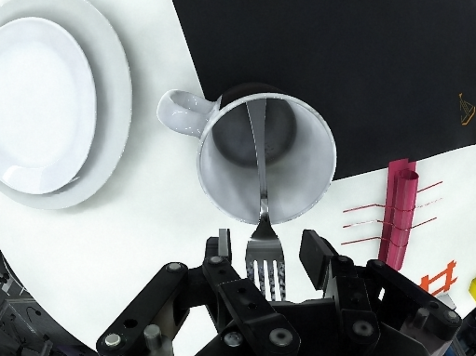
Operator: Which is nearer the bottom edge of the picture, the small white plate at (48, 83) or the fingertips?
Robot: the fingertips
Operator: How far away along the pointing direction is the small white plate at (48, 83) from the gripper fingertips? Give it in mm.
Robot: 77mm
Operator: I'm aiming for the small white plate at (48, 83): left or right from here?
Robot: left
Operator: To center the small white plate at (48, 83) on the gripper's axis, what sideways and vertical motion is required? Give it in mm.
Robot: left 196mm / up 126mm
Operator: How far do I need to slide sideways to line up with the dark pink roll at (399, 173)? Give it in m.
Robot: right 0.181m
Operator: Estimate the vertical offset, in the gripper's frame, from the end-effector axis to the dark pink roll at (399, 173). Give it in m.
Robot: up 0.030m
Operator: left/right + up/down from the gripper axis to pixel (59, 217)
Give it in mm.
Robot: left 240mm / down 33mm
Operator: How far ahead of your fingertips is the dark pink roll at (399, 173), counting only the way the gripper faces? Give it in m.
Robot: 0.108m
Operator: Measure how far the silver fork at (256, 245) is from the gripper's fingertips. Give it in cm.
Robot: 0.9cm
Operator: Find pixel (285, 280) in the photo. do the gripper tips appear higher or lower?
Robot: higher
